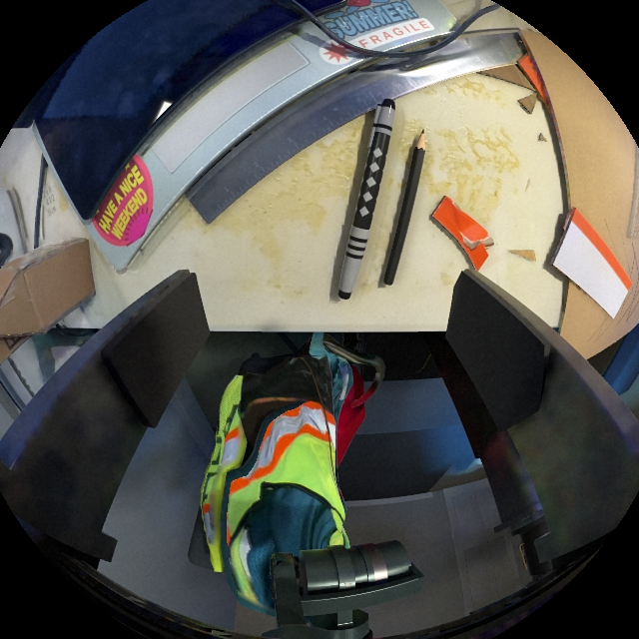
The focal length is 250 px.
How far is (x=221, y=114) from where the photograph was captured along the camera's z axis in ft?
0.346

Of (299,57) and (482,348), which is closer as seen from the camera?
(482,348)

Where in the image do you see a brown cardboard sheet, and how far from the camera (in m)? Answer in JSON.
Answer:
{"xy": [594, 336], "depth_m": 0.186}

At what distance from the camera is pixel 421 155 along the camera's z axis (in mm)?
122

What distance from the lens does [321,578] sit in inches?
5.20

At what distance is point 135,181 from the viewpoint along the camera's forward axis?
123 millimetres

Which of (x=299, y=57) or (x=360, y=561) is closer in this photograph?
(x=299, y=57)

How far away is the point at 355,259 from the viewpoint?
0.155 m

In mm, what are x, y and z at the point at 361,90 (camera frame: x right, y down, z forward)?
(26, -139, 105)

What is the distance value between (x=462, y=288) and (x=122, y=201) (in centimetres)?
21.4

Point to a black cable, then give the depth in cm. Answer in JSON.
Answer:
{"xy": [343, 42], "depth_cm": 7.6}

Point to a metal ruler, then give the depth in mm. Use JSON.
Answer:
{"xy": [391, 76], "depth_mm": 98}

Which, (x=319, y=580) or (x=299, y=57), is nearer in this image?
(x=299, y=57)

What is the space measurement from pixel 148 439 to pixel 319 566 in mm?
1399

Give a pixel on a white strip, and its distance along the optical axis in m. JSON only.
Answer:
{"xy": [595, 257], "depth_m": 0.133}

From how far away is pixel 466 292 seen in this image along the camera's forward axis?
2.49 inches

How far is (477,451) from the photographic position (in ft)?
1.447

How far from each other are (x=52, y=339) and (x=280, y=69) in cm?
53.0

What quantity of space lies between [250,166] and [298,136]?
35mm

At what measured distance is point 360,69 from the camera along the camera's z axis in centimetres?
9.7

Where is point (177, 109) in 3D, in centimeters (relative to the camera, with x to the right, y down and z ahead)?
(-9.0, -13.3, 10.0)

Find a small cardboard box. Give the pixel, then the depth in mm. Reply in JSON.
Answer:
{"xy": [55, 285], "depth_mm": 125}
